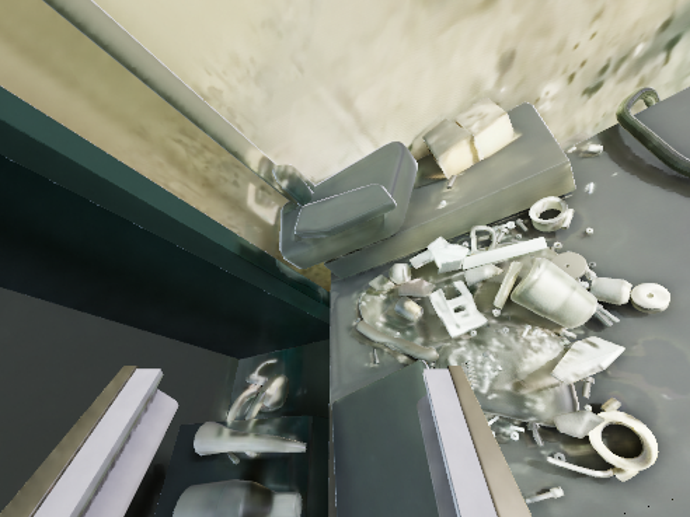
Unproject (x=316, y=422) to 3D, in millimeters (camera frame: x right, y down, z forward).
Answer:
(-36, 210, 391)

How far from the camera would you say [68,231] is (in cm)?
33.0

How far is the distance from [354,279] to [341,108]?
0.18 meters

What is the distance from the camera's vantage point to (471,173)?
0.924 feet

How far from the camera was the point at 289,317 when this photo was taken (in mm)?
501

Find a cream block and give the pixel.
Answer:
(477, 118)

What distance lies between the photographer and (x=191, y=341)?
0.62 meters

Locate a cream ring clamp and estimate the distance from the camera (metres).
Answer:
[651,449], 0.153 metres

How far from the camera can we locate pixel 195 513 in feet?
1.03

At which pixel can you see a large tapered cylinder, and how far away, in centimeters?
(561,303), 18.8 centimeters

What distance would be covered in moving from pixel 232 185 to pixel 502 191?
28.6cm

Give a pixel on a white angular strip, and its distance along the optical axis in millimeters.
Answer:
[584, 350], 184 millimeters

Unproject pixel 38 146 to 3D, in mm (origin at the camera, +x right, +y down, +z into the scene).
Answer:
(-213, -78, 219)

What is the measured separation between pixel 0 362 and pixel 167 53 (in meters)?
0.48

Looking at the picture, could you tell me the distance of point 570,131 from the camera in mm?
333

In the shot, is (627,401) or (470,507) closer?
(470,507)

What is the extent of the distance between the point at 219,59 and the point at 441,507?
0.32 metres

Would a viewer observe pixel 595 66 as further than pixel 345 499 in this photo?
Yes

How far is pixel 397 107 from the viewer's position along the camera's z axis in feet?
0.99

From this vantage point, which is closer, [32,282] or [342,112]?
[342,112]

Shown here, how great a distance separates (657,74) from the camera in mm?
291
